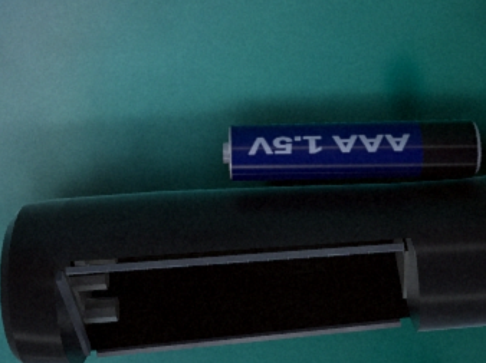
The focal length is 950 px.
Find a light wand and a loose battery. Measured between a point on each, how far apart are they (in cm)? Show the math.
Light wand: at (432, 267), depth ≈ 15.6 cm
Loose battery: at (422, 139), depth ≈ 16.3 cm
Difference across the image ≈ 2.0 cm
Depth difference = 16.3 - 15.6 = 0.7 cm
Distance = sqrt(difference across the image^2 + depth difference^2) = sqrt(2.0^2 + 0.7^2) = 2.1 cm
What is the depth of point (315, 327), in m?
0.17
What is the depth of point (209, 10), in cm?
15.8
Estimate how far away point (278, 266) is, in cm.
18.3
